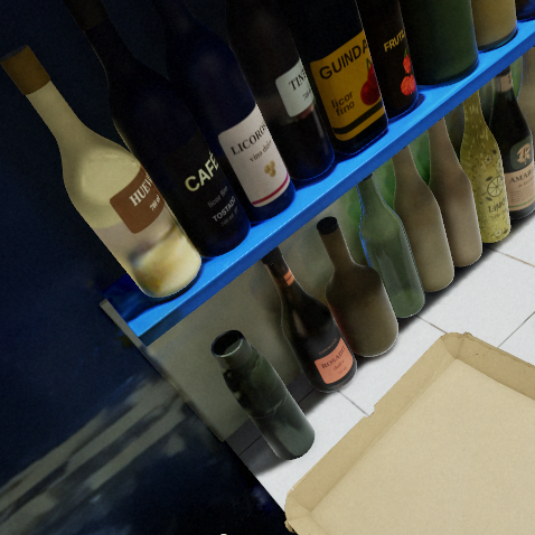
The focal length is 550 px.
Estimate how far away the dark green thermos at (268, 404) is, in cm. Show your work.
True span ~ 7.0 cm
Edge pixels: (250, 418), (288, 391)
Apparent span = sqrt((288 - 250)**2 + (418 - 391)**2) = 47 px
Distance from the camera = focal length * true span / apparent span = 550 * 7.0 / 47 = 81.9 cm
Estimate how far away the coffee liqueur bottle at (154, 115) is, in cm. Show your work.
True span ~ 7.6 cm
Edge pixels: (119, 135), (183, 100)
Apparent span = sqrt((183 - 119)**2 + (135 - 100)**2) = 73 px
Distance from the camera = focal length * true span / apparent span = 550 * 7.6 / 73 = 57.3 cm
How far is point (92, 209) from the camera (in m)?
0.57
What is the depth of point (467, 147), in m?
0.92
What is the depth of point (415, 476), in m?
0.72
